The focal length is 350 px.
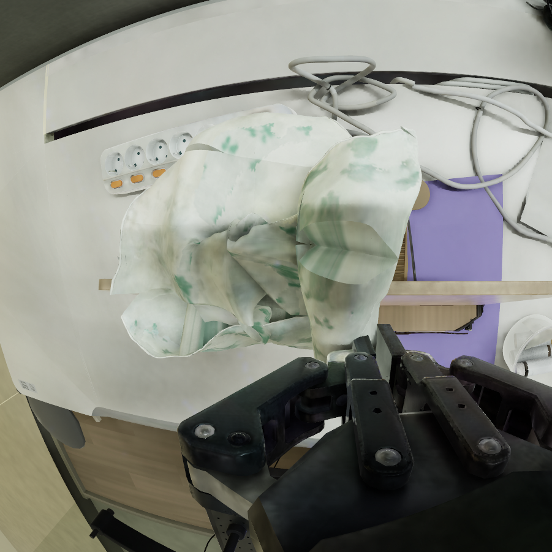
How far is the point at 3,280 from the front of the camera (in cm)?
66.4

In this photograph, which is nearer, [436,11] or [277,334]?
[277,334]

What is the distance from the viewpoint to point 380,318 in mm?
452

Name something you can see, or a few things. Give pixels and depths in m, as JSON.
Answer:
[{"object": "patterned cloth", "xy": [310, 230], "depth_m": 0.146}, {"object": "white cable", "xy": [475, 126], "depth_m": 0.385}]

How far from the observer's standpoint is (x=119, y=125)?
1.660ft

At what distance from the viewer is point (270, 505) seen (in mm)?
62

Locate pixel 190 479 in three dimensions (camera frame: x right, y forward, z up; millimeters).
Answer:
(-25, 86, -58)

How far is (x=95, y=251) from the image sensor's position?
57.3cm

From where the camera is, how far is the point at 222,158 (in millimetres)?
194

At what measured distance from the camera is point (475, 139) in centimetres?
38.8

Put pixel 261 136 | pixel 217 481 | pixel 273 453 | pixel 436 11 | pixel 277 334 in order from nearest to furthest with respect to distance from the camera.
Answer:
1. pixel 217 481
2. pixel 273 453
3. pixel 261 136
4. pixel 277 334
5. pixel 436 11

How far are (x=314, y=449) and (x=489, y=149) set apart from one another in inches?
18.64

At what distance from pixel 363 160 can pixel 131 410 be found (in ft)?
2.29

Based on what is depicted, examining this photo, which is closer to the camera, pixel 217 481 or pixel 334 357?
pixel 217 481

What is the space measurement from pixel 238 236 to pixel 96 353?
0.59 m

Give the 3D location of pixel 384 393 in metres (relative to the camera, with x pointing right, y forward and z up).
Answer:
(0.030, 0.091, -0.033)

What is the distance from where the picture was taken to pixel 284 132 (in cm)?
19.0

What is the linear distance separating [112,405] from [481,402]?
2.411ft
